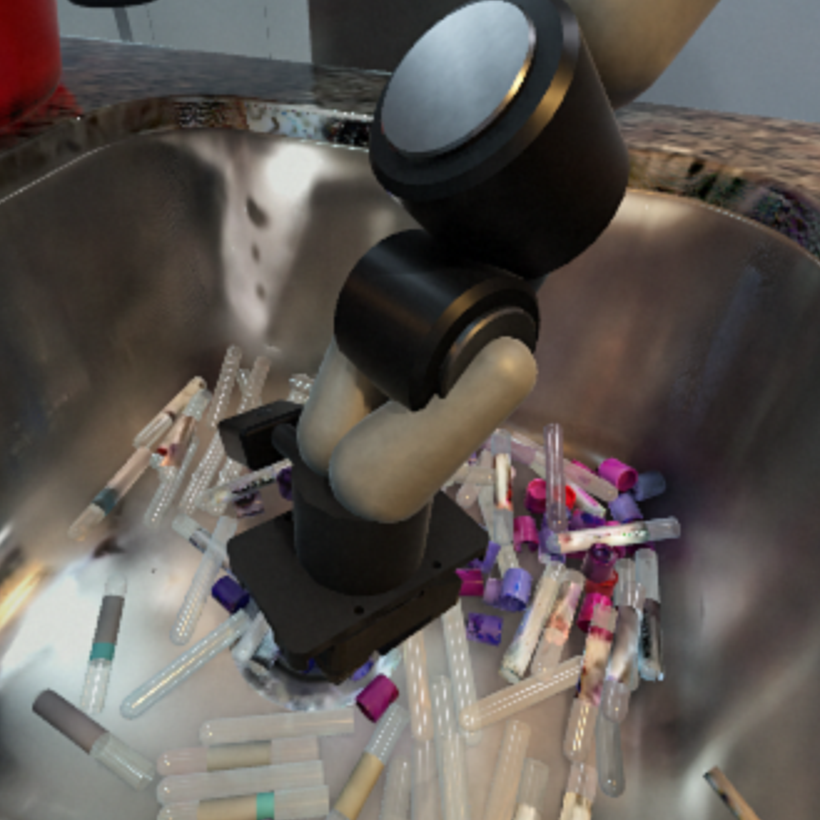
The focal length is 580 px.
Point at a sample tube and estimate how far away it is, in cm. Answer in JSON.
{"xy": [532, 793], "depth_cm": 26.5}
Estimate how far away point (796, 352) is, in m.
0.262
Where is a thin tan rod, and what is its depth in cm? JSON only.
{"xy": [736, 803], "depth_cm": 5.7}
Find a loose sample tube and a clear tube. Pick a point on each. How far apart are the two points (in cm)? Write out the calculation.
Loose sample tube: pixel (636, 534), depth ≈ 34.2 cm
Clear tube: pixel (218, 778), depth ≈ 27.1 cm
Offset across the image ≈ 25.0 cm
Depth offset = 34.2 − 27.1 = 7.1 cm
Distance = √(offset across the image² + depth offset²) = √(25.0² + 7.1²) = 26.0 cm
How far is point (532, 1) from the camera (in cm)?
14.9
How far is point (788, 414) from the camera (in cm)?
25.5
